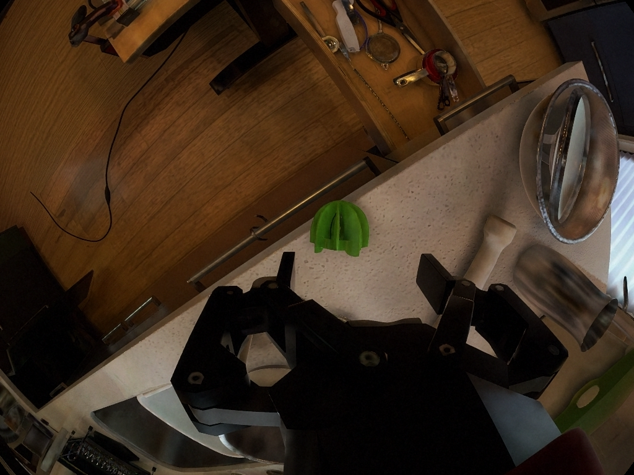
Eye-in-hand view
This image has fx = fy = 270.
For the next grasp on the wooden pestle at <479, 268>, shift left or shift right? right
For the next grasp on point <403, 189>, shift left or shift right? right
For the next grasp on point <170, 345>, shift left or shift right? left
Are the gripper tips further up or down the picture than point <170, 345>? up
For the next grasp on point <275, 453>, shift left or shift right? left
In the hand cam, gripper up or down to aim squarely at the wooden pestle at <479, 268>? down
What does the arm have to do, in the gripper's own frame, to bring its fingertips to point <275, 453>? left by 0.095 m, then down by 0.389 m, then forward by 0.036 m
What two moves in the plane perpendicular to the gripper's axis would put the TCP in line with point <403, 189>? right by 0.070 m, then up by 0.023 m
